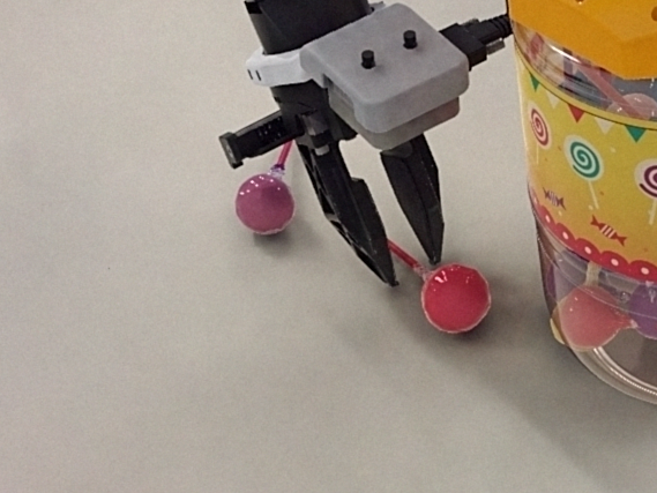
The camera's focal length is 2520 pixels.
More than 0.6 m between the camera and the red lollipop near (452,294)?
Yes.
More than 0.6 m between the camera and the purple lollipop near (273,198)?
Yes.
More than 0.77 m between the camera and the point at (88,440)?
Yes.
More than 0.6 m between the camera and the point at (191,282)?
Yes.
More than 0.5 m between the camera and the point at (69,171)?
Yes.
